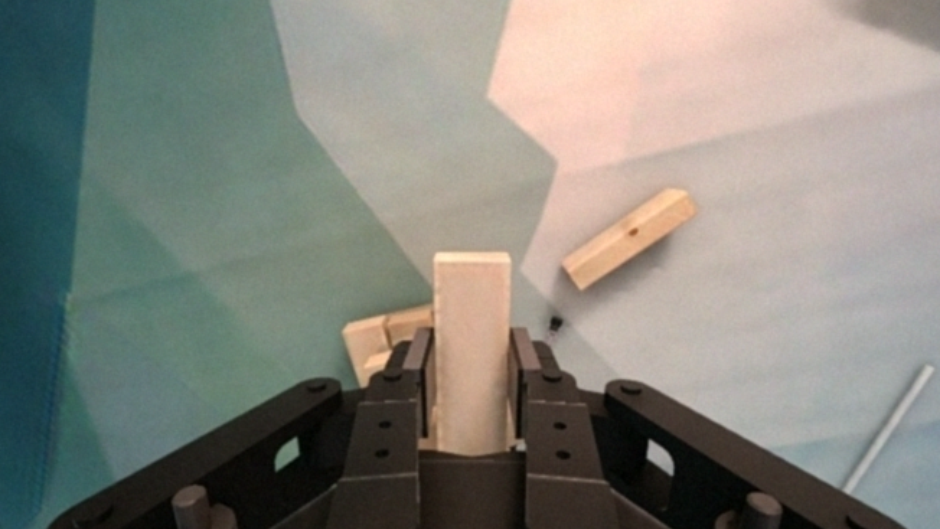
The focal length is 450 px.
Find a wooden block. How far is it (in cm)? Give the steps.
Location: (464, 312)
Endpoints: (435, 353), (508, 353)
Span in pixels = 508 - 435 = 73 px
Physical span: about 2.4 cm
Depth = focal length * physical span / span in pixels = 450 * 2.4 / 73 = 14.8 cm
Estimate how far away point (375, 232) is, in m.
0.278
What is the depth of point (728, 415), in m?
0.310
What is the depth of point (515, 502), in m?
0.074
